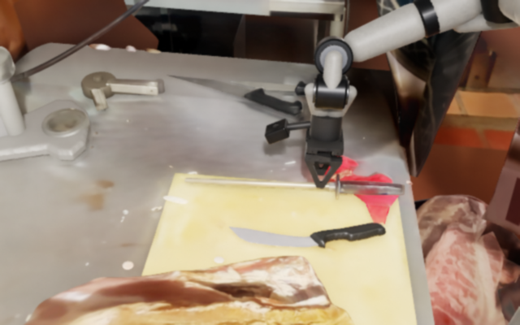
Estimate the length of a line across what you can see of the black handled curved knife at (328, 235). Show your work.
Real span ≈ 25.5 cm
Edge pixels: (240, 238), (384, 234)
Span in the image = sqrt((384 - 240)^2 + (238 - 234)^2) = 144 px
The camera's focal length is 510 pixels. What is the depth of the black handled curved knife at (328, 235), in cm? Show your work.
Distance from the camera = focal length * real span / span in the image = 510 * 25.5 / 144 = 90.3 cm
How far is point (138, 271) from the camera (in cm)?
87.4
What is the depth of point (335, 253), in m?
0.884
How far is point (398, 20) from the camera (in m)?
0.808
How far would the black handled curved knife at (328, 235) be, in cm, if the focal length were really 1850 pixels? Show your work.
Distance from the camera = focal length * real span / span in the image = 1850 * 25.5 / 144 = 327.6 cm
